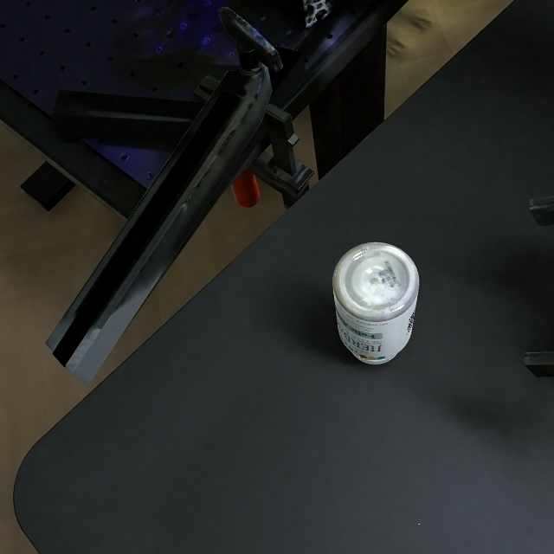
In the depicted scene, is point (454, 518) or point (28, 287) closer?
point (454, 518)

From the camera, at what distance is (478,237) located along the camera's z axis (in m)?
0.512

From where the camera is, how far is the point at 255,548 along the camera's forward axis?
443 millimetres

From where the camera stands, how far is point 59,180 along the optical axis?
1.450 m

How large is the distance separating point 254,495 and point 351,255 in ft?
0.584

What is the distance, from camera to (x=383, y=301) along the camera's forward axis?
0.389m

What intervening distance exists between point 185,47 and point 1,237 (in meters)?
0.977

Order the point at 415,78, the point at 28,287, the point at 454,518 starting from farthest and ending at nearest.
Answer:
the point at 415,78
the point at 28,287
the point at 454,518

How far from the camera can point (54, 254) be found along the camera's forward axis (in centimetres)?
141.4

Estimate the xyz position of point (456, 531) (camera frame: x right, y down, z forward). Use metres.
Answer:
(0.113, 0.161, 0.432)

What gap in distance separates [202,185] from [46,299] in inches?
38.72

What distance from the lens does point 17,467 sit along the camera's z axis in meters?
1.240

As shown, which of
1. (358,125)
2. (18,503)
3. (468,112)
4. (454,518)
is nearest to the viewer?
(454,518)

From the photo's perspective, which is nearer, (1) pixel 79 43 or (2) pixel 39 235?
(1) pixel 79 43

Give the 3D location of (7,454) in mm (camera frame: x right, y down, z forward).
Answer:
(-494, 326, 1252)

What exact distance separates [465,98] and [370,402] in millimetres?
267

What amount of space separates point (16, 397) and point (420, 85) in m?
1.044

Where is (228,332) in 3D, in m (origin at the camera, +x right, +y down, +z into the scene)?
(-0.036, 0.041, 0.506)

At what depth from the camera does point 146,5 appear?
64.5 cm

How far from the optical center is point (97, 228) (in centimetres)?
142.7

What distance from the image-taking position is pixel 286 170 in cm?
61.2

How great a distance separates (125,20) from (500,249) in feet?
1.319

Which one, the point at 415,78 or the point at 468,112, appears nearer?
the point at 468,112
